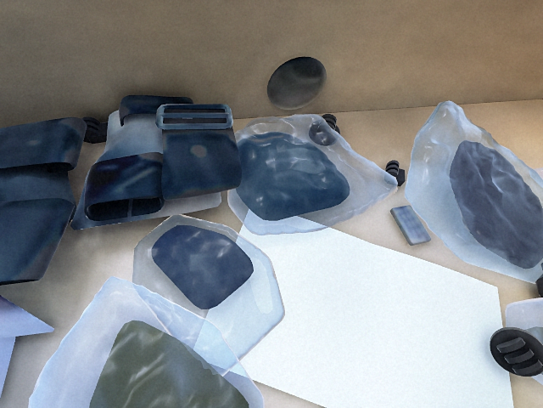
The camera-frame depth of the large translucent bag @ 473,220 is 8 in.
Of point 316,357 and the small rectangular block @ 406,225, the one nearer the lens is point 316,357.
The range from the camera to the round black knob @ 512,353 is 7 in.
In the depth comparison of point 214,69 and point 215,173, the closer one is point 215,173.
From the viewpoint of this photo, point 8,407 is 6 in away.
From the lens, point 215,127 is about 7 in away.
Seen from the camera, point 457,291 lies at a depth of 8 in.
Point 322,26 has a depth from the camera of 8 in.
